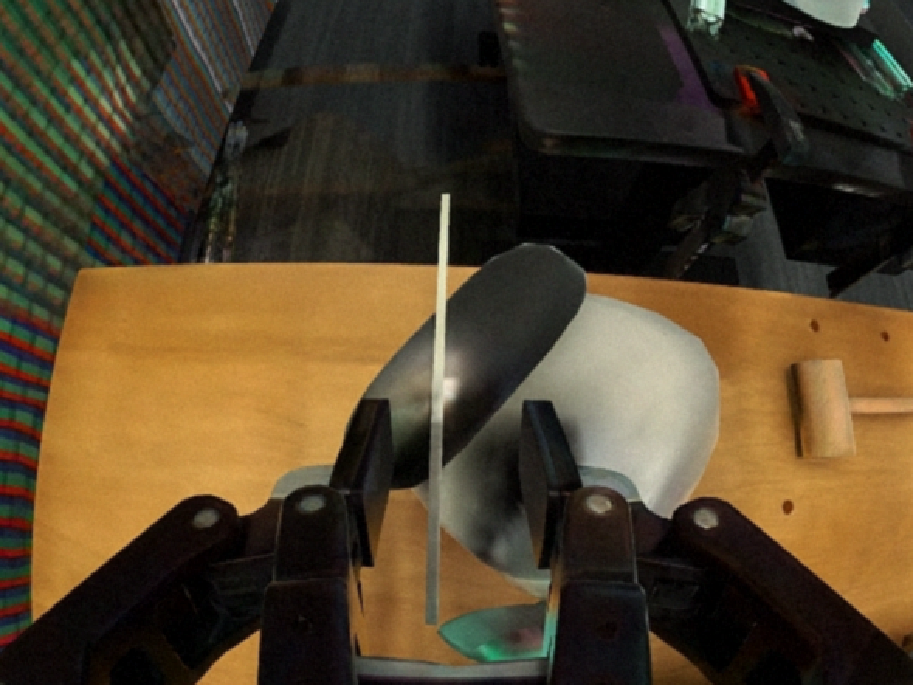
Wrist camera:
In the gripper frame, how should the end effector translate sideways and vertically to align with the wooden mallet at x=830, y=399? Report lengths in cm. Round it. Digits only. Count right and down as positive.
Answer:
24, 6
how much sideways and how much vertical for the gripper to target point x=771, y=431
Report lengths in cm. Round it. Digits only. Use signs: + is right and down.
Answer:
20, 9
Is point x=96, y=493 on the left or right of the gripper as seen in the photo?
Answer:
left
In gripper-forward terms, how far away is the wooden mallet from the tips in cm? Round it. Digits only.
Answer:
12
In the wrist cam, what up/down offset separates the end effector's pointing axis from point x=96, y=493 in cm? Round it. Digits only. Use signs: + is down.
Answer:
12
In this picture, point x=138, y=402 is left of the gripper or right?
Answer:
left
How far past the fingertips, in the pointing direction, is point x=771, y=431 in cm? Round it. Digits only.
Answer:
13
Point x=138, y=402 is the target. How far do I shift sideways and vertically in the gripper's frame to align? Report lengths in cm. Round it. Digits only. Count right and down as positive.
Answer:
-21, 7
